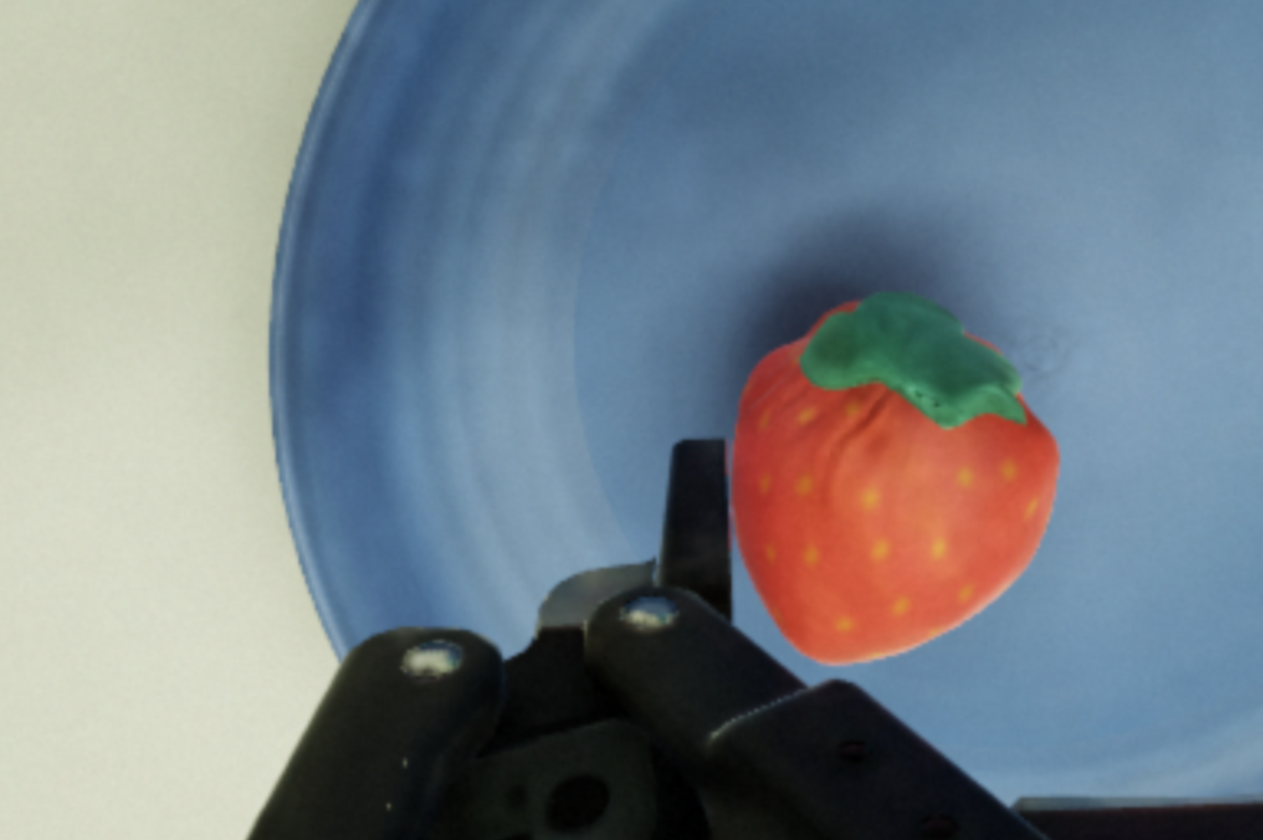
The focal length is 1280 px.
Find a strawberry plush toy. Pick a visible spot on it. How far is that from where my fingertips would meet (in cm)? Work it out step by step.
Where the fingertips would meet: pixel (1002, 467), depth ≈ 16.9 cm
Strawberry plush toy: pixel (916, 516), depth ≈ 18.1 cm
Forward = object depth - fingertip depth = 18.1 - 16.9 = 1.2 cm
Right of the fingertips ≈ -1.0 cm
Down from the fingertips ≈ 0.9 cm
Distance = √(forward² + right² + down²) = √(1.2² + (-1.0)² + 0.9²) = 1.8 cm
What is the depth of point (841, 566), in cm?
18.3
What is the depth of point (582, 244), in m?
0.220
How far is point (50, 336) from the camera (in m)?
0.228
